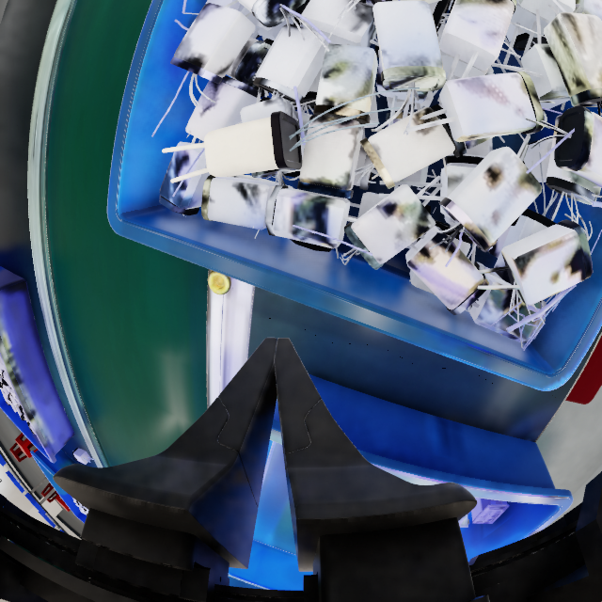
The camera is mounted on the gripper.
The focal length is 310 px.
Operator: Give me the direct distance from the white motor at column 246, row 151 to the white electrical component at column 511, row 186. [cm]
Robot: ~11.9 cm.
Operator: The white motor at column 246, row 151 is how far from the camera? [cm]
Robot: ~12.9 cm.
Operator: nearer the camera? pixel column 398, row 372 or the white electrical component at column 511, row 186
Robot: The white electrical component at column 511, row 186.
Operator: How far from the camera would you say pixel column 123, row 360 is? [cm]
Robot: ~34.0 cm.
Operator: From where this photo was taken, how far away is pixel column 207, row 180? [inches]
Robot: ~6.6 in.
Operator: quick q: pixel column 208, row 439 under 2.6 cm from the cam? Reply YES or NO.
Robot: NO.
